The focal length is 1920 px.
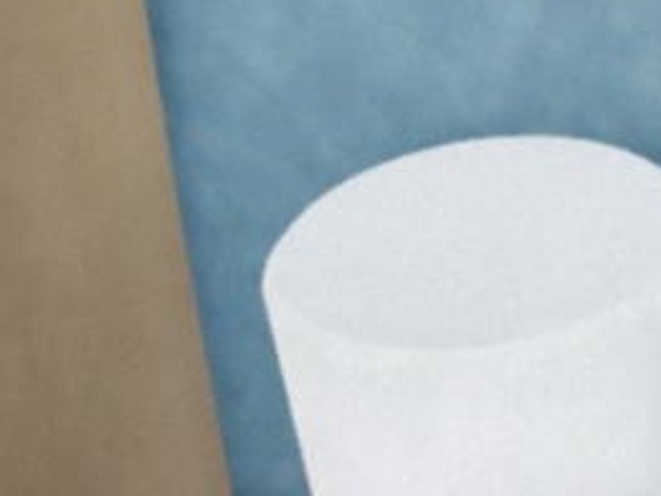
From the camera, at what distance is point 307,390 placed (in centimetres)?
14.0

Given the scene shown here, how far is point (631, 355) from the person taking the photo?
133mm

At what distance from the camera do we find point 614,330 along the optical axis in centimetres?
13.2

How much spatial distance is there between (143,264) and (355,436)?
0.042m

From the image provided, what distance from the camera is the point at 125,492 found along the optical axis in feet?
0.572

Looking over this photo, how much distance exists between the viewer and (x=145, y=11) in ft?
0.548

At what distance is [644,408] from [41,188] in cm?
5.2

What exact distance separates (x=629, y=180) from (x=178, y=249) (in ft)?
0.159

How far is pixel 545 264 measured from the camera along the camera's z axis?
139 mm

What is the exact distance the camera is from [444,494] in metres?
0.136

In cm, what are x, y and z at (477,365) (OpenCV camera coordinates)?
(1.0, 0.8, 13.0)

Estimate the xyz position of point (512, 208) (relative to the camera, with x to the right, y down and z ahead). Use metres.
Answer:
(0.014, -0.003, 0.147)

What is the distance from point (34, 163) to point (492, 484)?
0.152 feet

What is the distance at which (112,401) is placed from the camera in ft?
0.560

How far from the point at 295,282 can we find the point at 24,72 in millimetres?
28

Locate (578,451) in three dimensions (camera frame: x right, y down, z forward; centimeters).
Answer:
(1.7, 1.4, 13.4)

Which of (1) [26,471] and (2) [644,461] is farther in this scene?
(1) [26,471]

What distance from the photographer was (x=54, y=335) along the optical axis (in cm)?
16.1
